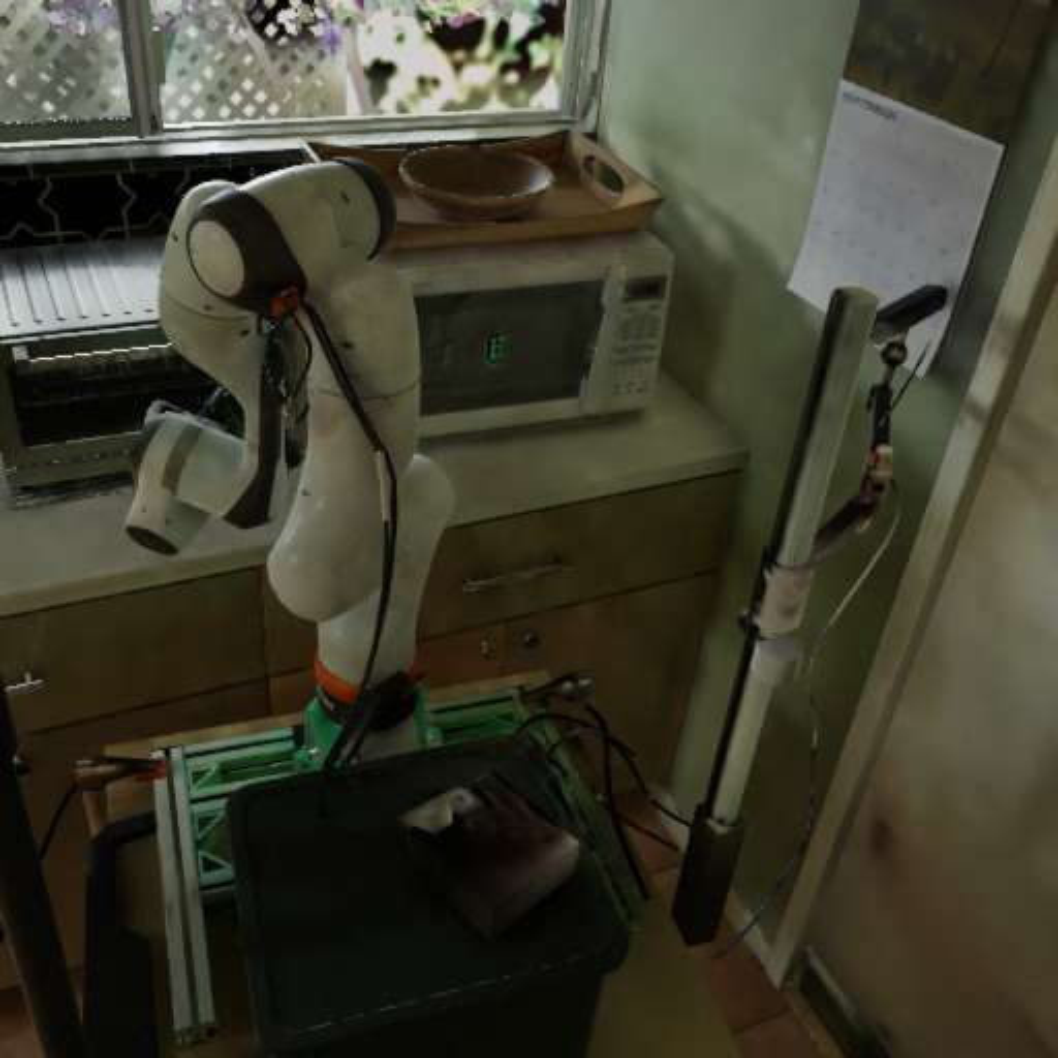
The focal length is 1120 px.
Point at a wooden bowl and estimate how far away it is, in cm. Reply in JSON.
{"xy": [459, 184], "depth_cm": 187.0}
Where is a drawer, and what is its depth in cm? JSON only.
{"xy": [608, 527], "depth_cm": 185.2}
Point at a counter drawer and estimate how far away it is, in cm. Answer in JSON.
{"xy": [172, 635], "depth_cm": 159.6}
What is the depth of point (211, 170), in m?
1.892
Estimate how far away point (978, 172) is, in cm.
133.3
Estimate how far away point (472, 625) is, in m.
1.846
